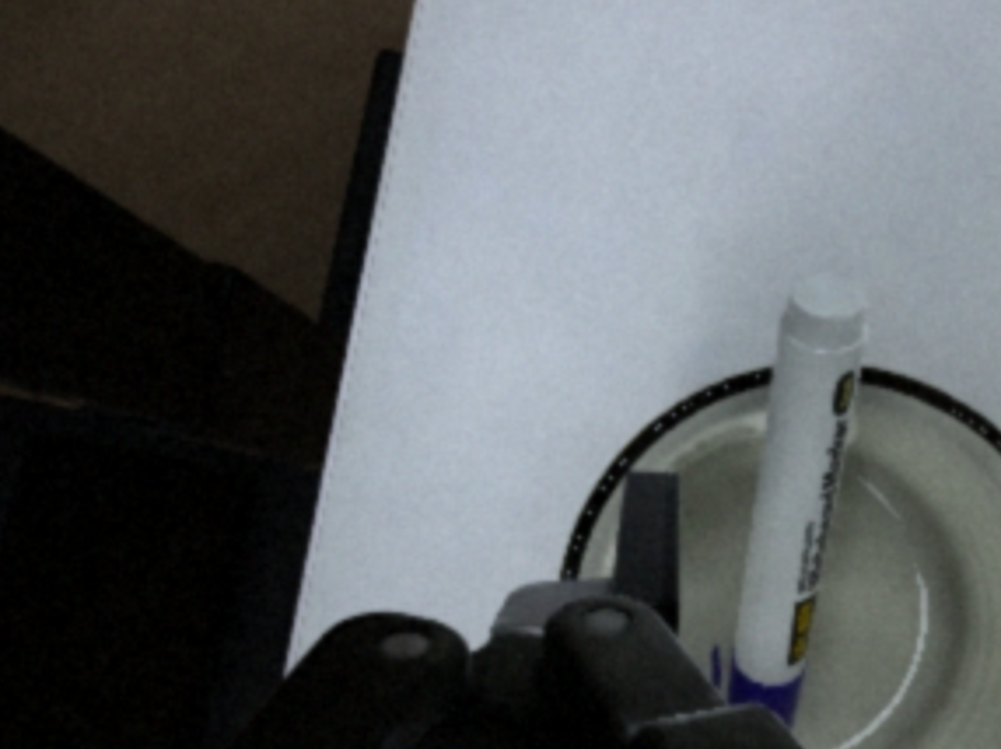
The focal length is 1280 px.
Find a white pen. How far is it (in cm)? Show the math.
Pixel: (813, 470)
Opposite edges: (759, 472), (839, 486)
Size in the image = sqrt((839 - 759)^2 + (486 - 472)^2) = 81 px
Actual size ≈ 1.4 cm
Depth = focal length * actual size / size in the image = 1280 * 1.4 / 81 = 22.1 cm
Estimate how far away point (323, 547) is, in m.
0.317
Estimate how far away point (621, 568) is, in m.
0.137
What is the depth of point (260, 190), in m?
1.067
